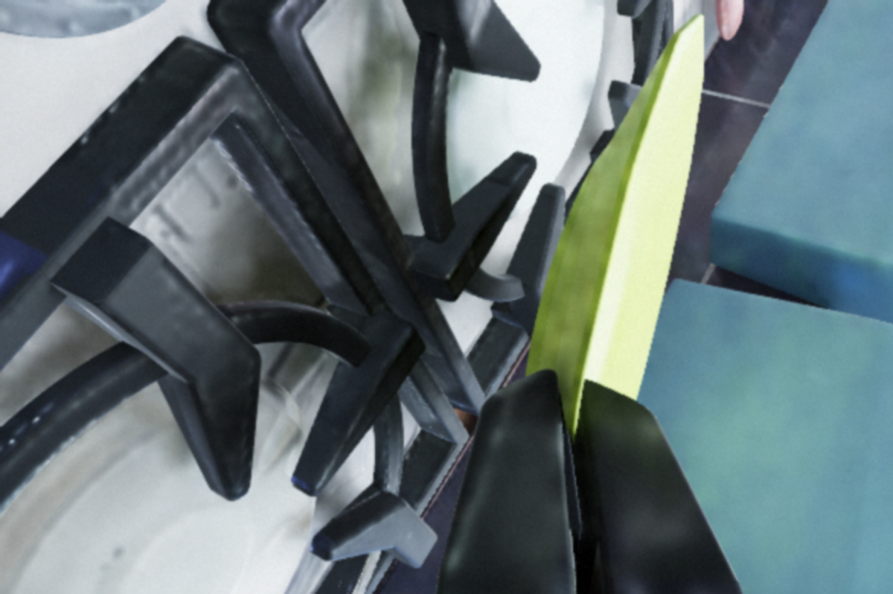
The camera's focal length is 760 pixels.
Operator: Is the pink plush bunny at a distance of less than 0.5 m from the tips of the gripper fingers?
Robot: Yep.
